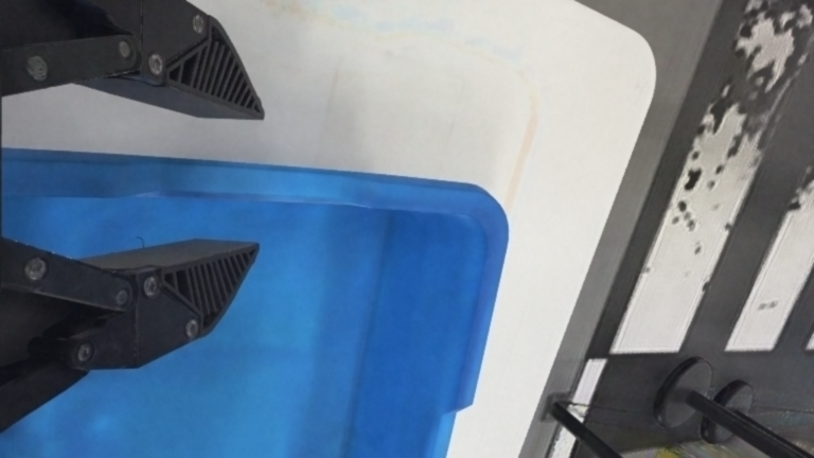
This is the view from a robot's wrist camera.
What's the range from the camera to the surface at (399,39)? It's about 27.1 centimeters away.
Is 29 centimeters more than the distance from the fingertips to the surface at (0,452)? Yes.
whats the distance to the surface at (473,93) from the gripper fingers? The fingertips are 16.1 centimeters from the surface at (473,93).
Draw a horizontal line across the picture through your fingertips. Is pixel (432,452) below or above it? Pixel (432,452) appears below the fingertips in the picture.
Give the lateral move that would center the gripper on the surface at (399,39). Maybe 5.0 centimeters to the right.
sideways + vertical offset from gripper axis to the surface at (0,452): The alignment correction needed for the surface at (0,452) in the gripper frame is 13.1 centimeters to the left and 12.6 centimeters down.
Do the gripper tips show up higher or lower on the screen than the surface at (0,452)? In the picture, the gripper tips appear higher than the surface at (0,452).
